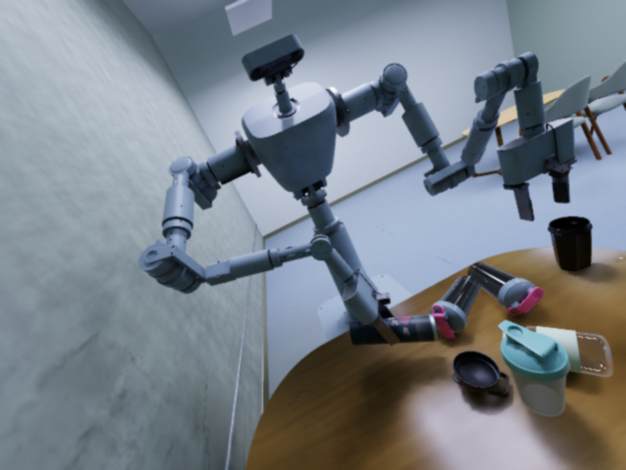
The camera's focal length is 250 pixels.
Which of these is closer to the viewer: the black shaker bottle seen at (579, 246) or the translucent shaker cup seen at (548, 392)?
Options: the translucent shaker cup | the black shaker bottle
the translucent shaker cup
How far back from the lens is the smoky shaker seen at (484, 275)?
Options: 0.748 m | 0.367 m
0.748 m
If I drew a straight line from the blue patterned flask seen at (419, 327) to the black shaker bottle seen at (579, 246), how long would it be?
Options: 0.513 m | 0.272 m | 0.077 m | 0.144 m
0.513 m
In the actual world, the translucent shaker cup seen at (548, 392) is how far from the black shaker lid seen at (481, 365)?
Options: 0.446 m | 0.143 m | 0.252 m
0.143 m
